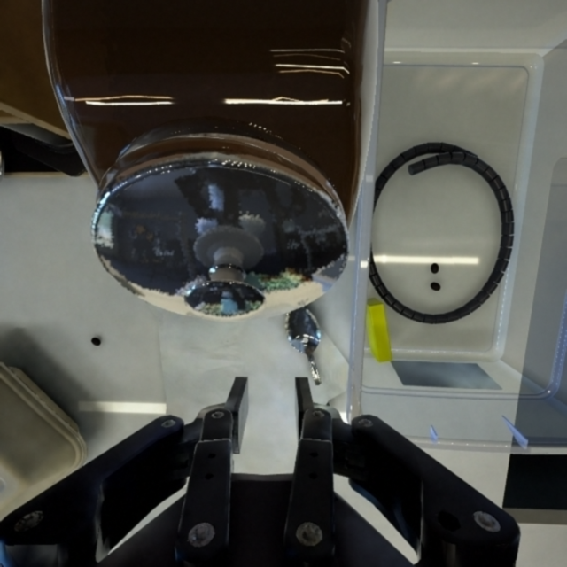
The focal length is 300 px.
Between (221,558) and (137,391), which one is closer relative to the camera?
(221,558)

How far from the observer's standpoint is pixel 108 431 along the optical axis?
0.351m

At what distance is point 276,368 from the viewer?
1.083ft

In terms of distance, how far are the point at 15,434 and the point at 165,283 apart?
267mm

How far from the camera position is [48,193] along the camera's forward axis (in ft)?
1.017

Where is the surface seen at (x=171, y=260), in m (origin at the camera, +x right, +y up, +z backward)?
(-0.054, 0.011, -0.146)

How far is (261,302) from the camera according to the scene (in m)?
0.146

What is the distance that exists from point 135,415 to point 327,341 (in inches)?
9.25

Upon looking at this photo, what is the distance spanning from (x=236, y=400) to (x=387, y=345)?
0.191 metres

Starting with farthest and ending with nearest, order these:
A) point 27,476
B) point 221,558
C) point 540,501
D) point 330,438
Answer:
point 540,501 → point 27,476 → point 330,438 → point 221,558

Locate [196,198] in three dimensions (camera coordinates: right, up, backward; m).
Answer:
(-0.034, 0.033, -0.118)

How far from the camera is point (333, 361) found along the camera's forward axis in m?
0.326

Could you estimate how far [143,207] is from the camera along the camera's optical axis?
0.121m

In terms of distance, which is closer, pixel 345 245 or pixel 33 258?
pixel 345 245

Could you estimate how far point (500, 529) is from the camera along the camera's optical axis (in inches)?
3.00

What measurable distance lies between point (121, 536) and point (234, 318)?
0.091 m

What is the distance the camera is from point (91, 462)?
0.100m
